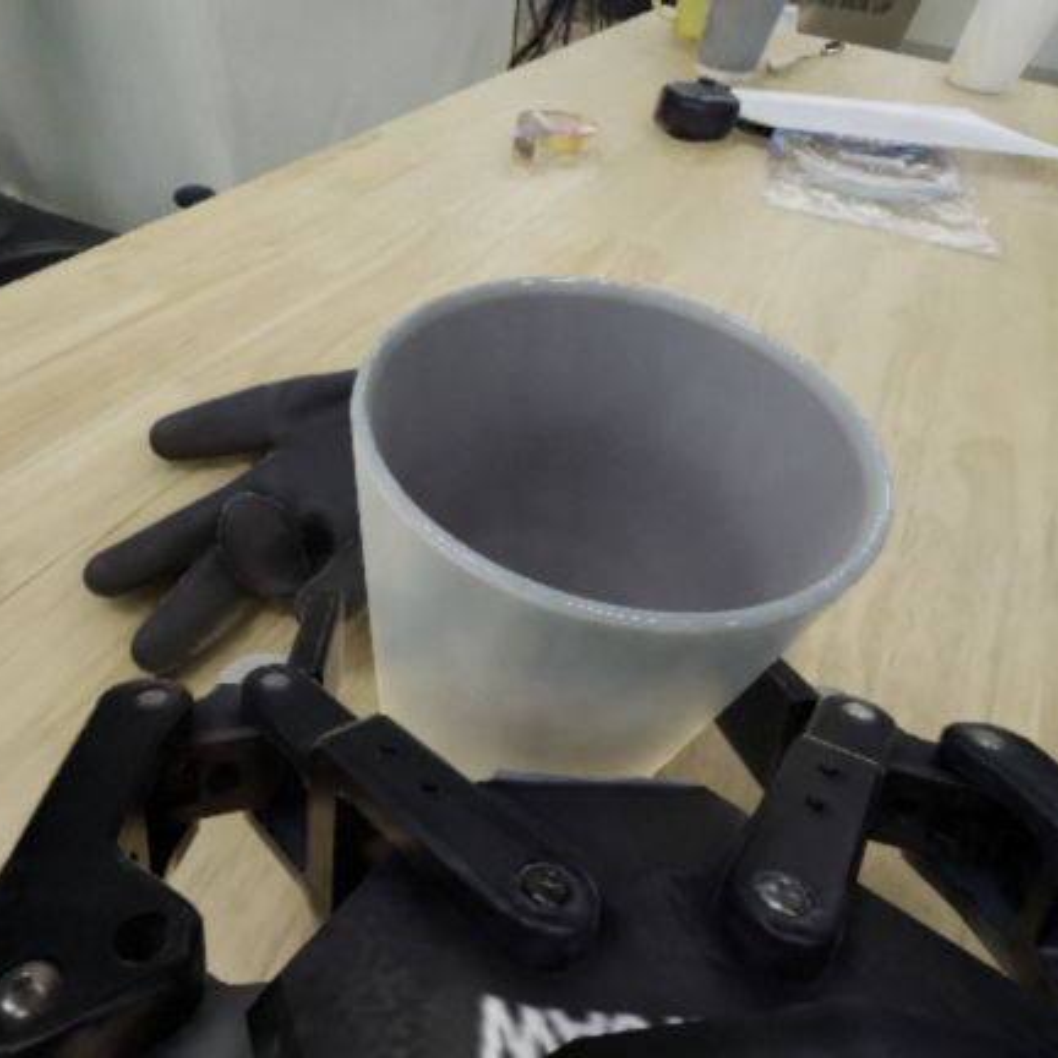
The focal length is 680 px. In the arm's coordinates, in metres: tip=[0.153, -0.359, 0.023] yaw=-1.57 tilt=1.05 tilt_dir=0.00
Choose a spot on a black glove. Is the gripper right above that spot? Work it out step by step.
Black glove: at (251, 522)
Spot straight below the gripper: (493, 694)
Offset right in the picture: about -0.080 m
Offset up in the picture: about 0.048 m
Picture right, in the arm's axes = (cos(yaw), sin(yaw)) = (cos(-1.57), sin(-1.57)) = (0.001, -1.000)
Picture up, in the arm's axes = (-sin(yaw), cos(yaw)) = (1.000, 0.001)
Move = offset right * picture right + offset up * picture up = -0.080 * (0.001, -1.000) + 0.048 * (1.000, 0.001) = (0.048, 0.080) m
Goal = tip + move = (0.153, -0.359) + (0.048, 0.080) = (0.201, -0.279) m
Distance to move = sqrt(0.048^2 + 0.080^2) = 0.093 m
Lined up (within 0.02 m)? 0.093 >= 0.02, so no
